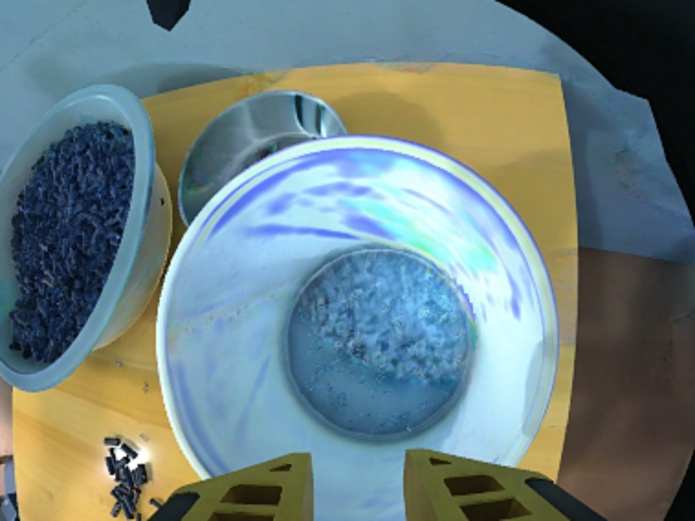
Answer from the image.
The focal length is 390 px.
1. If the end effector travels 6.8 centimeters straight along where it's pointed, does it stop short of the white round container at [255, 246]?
Yes
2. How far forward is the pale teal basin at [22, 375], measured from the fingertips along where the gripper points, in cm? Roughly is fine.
14 centimeters from the fingertips.
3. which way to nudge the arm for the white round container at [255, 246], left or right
The white round container at [255, 246]? left.
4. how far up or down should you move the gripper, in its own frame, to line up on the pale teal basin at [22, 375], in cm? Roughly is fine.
The gripper should go 7 centimeters down.
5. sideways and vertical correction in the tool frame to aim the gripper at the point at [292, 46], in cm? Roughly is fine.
Move 5 centimeters to the left and 19 centimeters up.
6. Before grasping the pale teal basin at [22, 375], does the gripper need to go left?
Yes
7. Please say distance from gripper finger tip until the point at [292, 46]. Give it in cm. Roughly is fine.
Distance is 35 centimeters.
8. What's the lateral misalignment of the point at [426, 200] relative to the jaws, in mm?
Should be 36 millimeters to the right.
